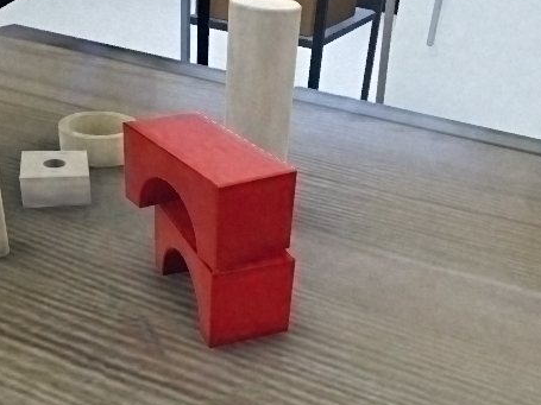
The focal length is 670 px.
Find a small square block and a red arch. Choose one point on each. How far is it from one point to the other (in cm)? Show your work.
Small square block: pixel (49, 178), depth ~ 28.8 cm
Red arch: pixel (230, 187), depth ~ 19.6 cm
Offset in the image plane ~ 8.9 cm
Depth offset = 28.8 - 19.6 = 9.2 cm
Total distance = sqrt(offset in the image plane**2 + depth offset**2) = sqrt(8.9**2 + 9.2**2) = 12.8 cm
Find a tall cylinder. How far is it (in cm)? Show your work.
Position in the image: (270, 61)
Edges: (226, 73), (294, 80)
Span in the image = sqrt((294 - 226)**2 + (80 - 73)**2) = 68 px
Physical span ~ 2.8 cm
Depth = focal length * physical span / span in the image = 670 * 2.8 / 68 = 27.6 cm
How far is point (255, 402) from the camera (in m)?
0.205
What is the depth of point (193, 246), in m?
0.220
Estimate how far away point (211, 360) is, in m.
0.219
